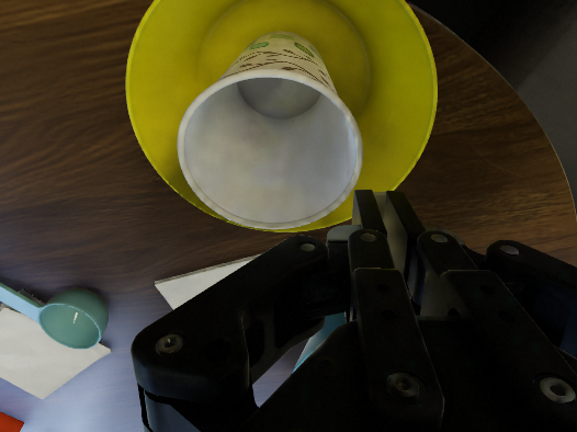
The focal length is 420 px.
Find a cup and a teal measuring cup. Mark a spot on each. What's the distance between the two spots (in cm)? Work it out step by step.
Cup: pixel (262, 163), depth ≈ 25.4 cm
Teal measuring cup: pixel (82, 329), depth ≈ 41.9 cm
Difference in the image plane ≈ 25.5 cm
Depth difference = 41.9 − 25.4 = 16.5 cm
Total distance = √(difference in the image plane² + depth difference²) = √(25.5² + 16.5²) = 30.4 cm
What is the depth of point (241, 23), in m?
0.27
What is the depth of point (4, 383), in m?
0.50
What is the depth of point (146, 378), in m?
0.08
